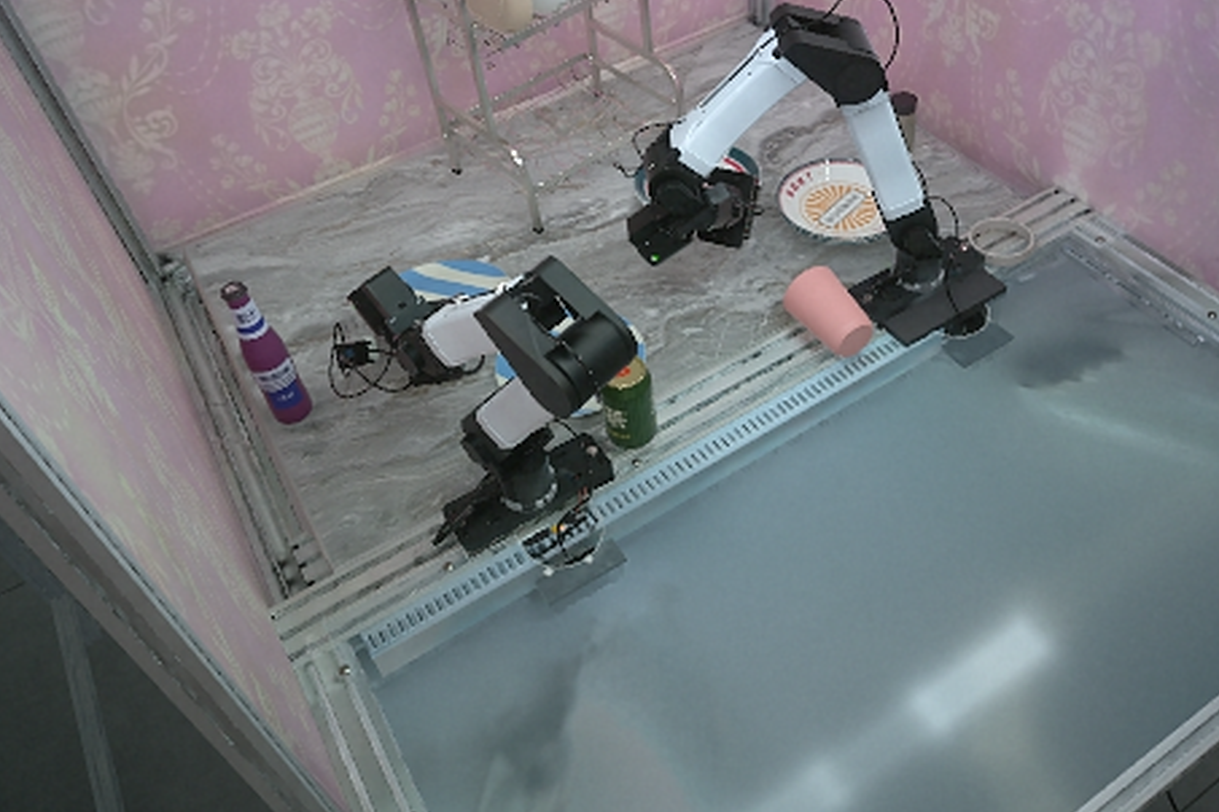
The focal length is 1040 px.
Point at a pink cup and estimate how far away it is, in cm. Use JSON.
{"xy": [830, 318], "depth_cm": 133.7}
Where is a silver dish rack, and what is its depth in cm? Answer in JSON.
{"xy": [644, 49], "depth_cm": 166.8}
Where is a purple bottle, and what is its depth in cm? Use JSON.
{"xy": [270, 375], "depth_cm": 128.6}
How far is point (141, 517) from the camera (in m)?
0.773
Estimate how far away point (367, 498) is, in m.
1.266
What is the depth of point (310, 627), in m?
1.150
